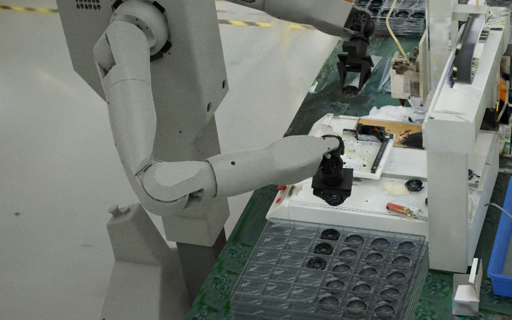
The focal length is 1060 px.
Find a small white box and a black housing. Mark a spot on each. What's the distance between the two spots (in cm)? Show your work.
Small white box: at (467, 298), depth: about 266.2 cm
Black housing: at (320, 264), depth: about 278.0 cm
Offset across the image: about 36.8 cm
Depth offset = 278.0 - 266.2 = 11.8 cm
Distance = sqrt(offset across the image^2 + depth offset^2) = sqrt(36.8^2 + 11.8^2) = 38.6 cm
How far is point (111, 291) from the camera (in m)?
3.420
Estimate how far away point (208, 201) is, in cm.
315.0
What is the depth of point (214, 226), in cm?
321.6
